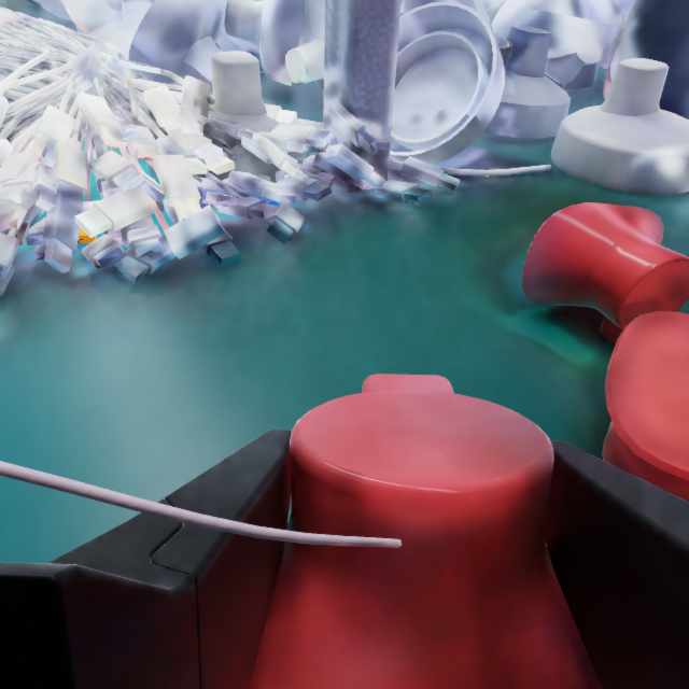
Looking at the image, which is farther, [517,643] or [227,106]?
[227,106]

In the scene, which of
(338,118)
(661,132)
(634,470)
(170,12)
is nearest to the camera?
(634,470)

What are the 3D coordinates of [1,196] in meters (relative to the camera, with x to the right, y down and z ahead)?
(-0.168, -0.073, 0.302)

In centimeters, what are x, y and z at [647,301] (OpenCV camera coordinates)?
(12.9, -1.8, 26.2)

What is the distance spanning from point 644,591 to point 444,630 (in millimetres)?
28

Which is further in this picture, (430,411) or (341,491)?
(430,411)

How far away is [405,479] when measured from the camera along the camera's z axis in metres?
0.084

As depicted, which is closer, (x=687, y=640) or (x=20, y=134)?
(x=687, y=640)

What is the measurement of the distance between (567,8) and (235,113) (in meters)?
0.330

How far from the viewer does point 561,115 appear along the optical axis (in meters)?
0.502

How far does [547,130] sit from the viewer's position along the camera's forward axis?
50.0cm

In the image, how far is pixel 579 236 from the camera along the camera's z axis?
26.7 cm

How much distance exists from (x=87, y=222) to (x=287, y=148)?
13.5 centimetres

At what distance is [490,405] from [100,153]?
315 mm

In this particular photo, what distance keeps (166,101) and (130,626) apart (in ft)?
1.278

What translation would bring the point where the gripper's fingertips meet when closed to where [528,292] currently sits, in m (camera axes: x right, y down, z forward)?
(0.076, -0.046, 0.178)

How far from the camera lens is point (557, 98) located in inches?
19.55

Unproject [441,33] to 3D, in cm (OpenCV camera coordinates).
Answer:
(6.9, -22.0, 43.7)

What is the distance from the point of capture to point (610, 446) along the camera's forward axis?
0.701 feet

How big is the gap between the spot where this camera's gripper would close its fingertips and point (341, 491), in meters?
0.027

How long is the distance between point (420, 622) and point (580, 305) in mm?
232

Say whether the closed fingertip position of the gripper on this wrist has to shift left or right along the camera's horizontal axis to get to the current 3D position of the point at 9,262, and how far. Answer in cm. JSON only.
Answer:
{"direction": "left", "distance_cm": 16.3}

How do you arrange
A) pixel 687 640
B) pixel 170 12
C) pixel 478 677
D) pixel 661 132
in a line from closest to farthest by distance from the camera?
pixel 687 640, pixel 478 677, pixel 661 132, pixel 170 12

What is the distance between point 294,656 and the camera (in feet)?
0.301

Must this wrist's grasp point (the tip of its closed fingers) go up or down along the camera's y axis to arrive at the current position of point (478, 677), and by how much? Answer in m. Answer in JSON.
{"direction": "down", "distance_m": 0.026}

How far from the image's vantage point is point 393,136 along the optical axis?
1.465 feet

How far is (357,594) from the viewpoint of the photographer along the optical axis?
89 millimetres
